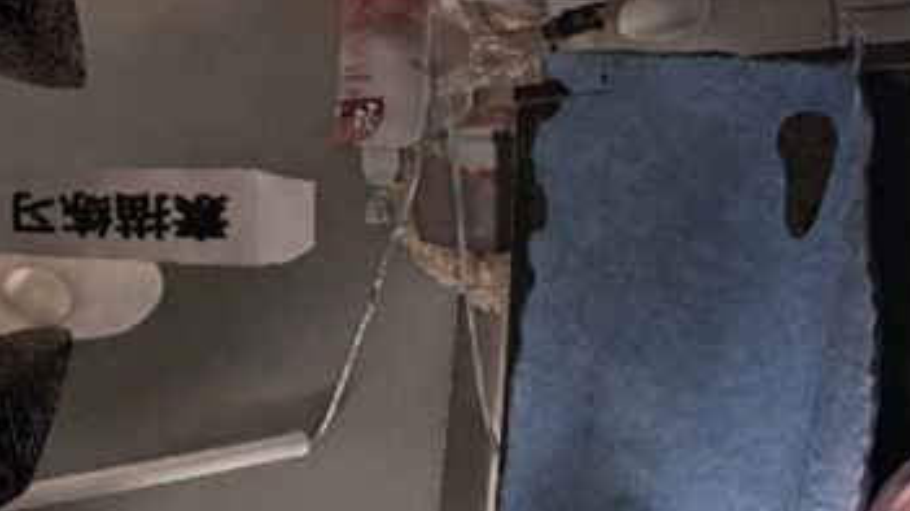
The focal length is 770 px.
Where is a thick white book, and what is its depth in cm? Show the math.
Pixel: (237, 234)
Edges: (60, 168), (60, 256)
Size in pixels = 256 - 168 = 88 px
Real size ≈ 2.2 cm
Distance = focal length * real size / size in pixels = 770 * 2.2 / 88 = 19.3 cm
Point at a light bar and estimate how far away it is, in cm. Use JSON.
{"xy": [291, 442], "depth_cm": 60.6}
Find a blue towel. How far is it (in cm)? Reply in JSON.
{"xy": [646, 385], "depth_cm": 40.3}
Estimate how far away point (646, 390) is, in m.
0.40
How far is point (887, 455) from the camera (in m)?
0.29
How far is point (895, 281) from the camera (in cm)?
28.6
